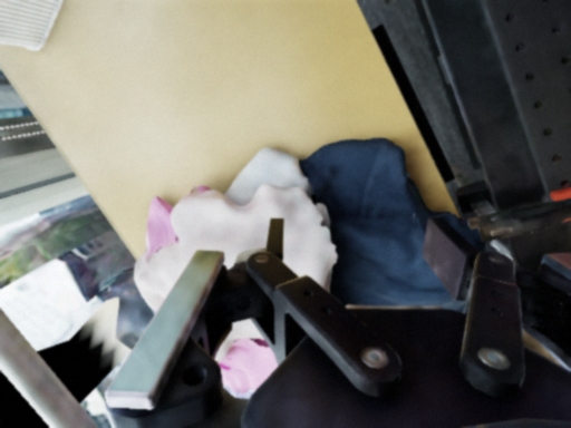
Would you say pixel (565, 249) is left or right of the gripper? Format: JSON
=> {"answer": "right"}
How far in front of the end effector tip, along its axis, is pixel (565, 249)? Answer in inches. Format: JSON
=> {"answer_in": 5.3}
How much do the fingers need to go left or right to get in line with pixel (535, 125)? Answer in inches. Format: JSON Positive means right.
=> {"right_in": 7.1}
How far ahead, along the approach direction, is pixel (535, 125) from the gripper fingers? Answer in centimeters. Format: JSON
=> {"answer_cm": 13.9}
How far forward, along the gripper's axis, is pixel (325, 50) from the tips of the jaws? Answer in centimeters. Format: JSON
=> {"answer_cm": 21.9}
